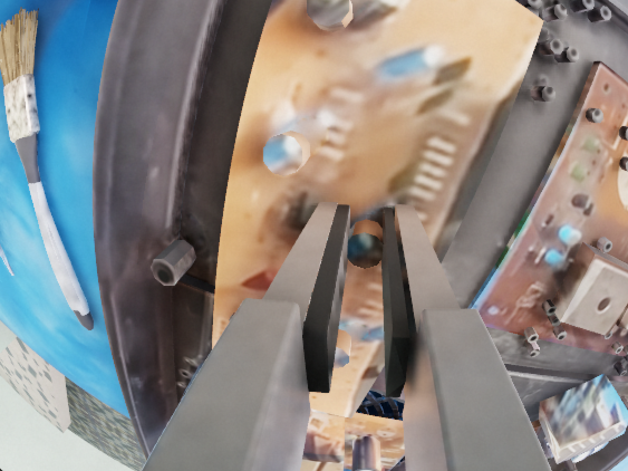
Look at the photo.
the paint brush at (20, 51) forward distance from tips along the gripper's pointing direction:
2.3cm
lateral and vertical gripper move to the paint brush at (20, 51):
Left: 15.8cm, then up: 7.2cm
